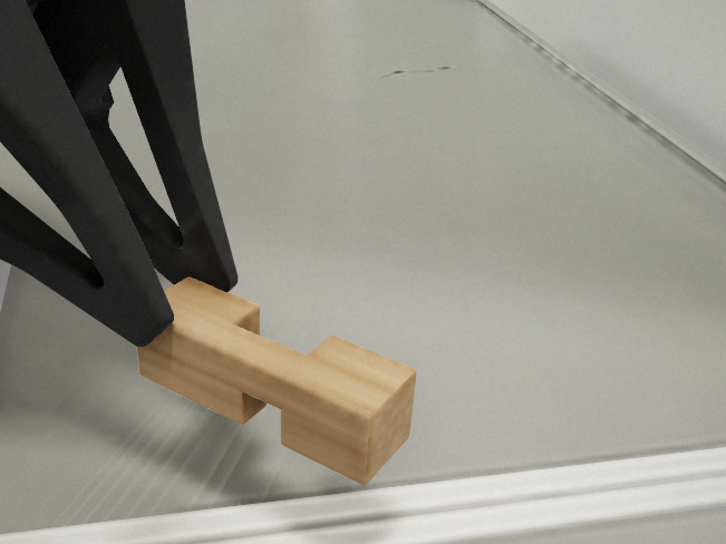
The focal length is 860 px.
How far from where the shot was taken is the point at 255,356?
175 mm

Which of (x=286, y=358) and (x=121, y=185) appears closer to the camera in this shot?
(x=286, y=358)

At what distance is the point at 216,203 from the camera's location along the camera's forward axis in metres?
0.193

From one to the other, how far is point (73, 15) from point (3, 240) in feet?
0.173

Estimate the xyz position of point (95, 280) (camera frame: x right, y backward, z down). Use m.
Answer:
(-0.058, -0.185, 0.002)

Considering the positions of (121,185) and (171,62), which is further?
(121,185)

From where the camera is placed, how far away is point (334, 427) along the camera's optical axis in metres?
0.167

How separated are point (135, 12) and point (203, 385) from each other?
3.16 inches

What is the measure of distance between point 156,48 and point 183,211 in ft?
0.116

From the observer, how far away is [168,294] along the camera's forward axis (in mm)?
193

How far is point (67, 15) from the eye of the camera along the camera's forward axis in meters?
0.195

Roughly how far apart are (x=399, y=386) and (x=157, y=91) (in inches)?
3.20

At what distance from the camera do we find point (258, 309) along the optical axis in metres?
0.192

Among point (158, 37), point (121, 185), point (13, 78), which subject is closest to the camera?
point (13, 78)

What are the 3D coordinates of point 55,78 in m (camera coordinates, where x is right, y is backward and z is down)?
(-0.059, -0.166, -0.037)

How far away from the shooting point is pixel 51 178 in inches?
6.63

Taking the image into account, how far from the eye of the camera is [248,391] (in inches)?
6.98
